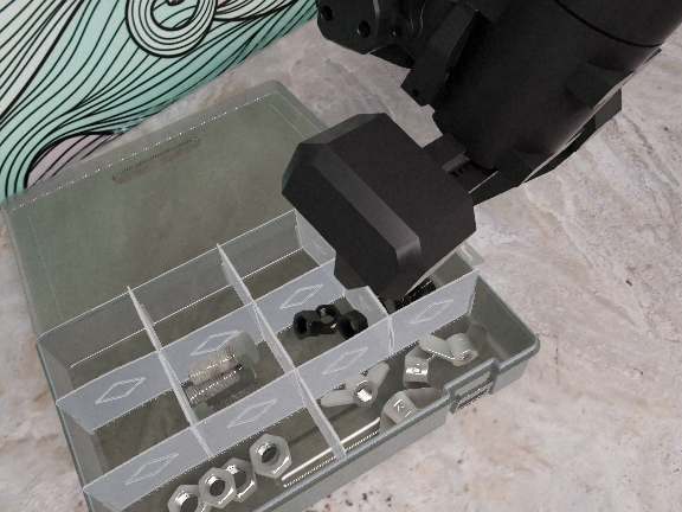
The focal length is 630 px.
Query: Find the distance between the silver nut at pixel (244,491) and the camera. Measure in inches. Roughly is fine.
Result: 16
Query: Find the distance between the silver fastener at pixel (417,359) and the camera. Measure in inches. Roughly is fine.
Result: 18
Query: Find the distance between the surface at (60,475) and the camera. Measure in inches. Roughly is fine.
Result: 17
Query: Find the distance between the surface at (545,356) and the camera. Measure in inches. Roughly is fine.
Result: 18
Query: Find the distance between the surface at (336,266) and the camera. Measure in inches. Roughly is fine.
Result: 12
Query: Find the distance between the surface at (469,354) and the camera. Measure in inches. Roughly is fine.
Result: 18
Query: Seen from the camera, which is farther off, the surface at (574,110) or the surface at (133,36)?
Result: surface at (133,36)
